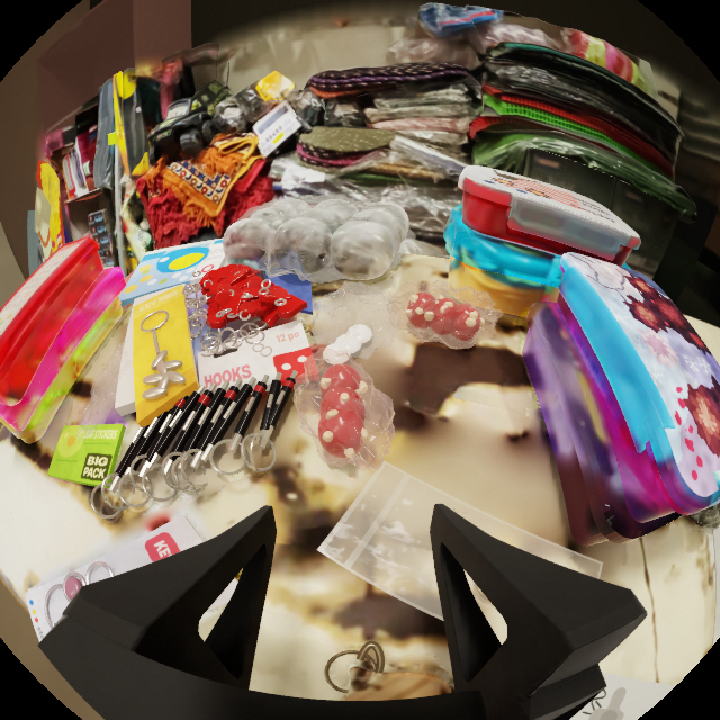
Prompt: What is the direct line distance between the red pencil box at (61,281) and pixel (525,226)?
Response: 40.3 centimeters

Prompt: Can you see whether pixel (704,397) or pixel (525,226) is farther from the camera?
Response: Pixel (525,226)

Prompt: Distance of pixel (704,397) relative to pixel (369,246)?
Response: 28.9 centimeters

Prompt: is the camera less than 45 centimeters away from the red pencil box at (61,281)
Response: Yes

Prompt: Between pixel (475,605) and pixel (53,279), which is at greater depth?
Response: Pixel (53,279)

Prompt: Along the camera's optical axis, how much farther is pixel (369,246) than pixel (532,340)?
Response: 5.4 centimeters

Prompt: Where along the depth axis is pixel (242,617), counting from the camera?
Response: 6.8 centimeters

